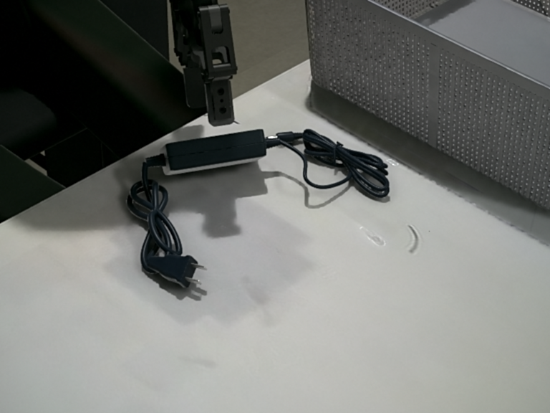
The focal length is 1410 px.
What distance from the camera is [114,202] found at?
124.1cm

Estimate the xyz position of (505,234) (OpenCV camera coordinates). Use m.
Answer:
(0.199, 0.024, 1.214)

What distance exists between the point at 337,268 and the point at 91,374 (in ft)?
0.756

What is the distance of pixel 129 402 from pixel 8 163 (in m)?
0.625

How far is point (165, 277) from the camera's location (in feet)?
3.801

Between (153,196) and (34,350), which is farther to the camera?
(153,196)

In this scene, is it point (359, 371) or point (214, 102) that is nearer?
point (359, 371)

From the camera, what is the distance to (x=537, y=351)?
1102 mm

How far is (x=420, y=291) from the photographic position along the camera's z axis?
1.155 meters

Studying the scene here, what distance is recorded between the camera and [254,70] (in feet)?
9.158

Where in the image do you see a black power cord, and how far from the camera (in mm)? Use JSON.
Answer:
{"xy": [185, 160], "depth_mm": 1228}

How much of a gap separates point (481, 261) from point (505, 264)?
2.0 centimetres

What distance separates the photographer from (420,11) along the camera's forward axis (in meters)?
1.494

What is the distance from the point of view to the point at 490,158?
1.255 meters

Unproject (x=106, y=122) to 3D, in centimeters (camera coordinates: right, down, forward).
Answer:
(-21.6, -10.8, 180.2)

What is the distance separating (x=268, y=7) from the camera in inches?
117.44

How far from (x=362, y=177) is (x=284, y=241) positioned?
0.341 ft

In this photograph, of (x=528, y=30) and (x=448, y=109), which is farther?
(x=528, y=30)
